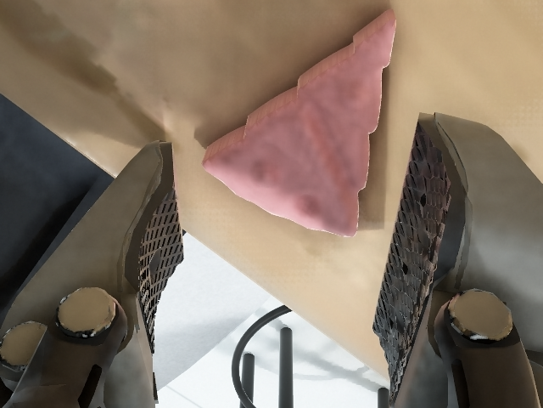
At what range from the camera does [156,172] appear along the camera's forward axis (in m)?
0.115

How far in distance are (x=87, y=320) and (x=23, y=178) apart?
65.4 centimetres

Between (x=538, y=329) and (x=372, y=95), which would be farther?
(x=372, y=95)

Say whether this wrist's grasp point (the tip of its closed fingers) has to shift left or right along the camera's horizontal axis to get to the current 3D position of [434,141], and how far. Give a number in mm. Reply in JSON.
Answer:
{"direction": "right", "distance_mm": 20}

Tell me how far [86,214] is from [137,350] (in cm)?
2.8

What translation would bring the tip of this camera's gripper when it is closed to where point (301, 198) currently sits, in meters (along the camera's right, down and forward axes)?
(0.003, 0.008, 0.007)

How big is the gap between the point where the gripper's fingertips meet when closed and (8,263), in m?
0.605

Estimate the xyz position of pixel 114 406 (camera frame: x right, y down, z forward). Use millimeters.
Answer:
(-24, 31, 98)

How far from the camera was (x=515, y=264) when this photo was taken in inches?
3.37

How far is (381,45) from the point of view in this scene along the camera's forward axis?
4.70 inches

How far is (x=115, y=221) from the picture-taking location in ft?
0.354

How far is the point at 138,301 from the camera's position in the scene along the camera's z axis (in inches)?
3.95

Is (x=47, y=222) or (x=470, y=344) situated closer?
(x=470, y=344)

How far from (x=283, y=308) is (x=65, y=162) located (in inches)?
16.75

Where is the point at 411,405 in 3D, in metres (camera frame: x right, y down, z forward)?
(0.021, 0.030, 0.096)

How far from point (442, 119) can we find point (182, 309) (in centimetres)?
63.7

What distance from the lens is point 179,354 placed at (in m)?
0.766

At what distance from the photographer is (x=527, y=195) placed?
0.088 m

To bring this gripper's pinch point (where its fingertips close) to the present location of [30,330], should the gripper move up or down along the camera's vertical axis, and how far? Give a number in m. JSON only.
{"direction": "down", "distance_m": 0.028}

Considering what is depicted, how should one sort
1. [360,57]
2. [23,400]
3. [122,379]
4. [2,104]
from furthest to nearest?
1. [2,104]
2. [360,57]
3. [122,379]
4. [23,400]

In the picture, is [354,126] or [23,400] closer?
[23,400]

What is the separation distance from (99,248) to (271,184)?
0.044 meters

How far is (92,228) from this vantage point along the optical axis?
0.107m

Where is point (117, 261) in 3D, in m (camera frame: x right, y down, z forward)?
(-0.025, 0.009, 0.103)

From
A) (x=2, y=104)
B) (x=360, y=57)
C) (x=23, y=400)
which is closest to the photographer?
(x=23, y=400)

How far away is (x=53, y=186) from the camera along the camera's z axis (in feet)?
2.302
